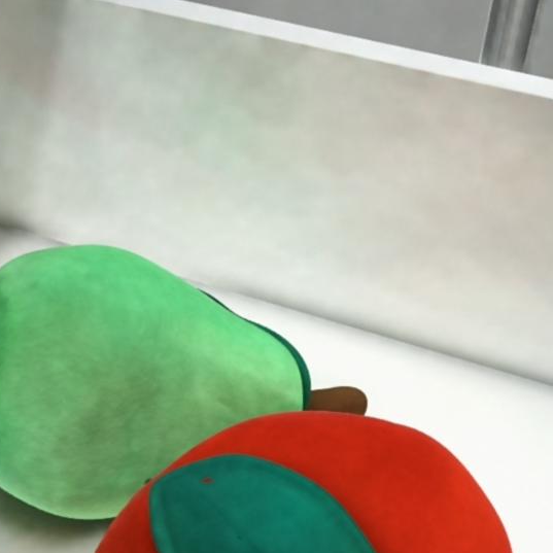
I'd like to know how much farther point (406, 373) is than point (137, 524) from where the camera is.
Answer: 13.3 cm
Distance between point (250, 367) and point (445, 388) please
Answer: 8.6 cm
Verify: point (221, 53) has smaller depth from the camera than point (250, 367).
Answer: no
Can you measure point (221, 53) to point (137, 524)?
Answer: 15.5 cm
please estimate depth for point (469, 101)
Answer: 24.9 cm
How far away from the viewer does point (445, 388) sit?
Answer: 28.4 cm
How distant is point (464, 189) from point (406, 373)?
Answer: 6.2 cm
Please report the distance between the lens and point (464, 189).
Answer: 26.4 cm
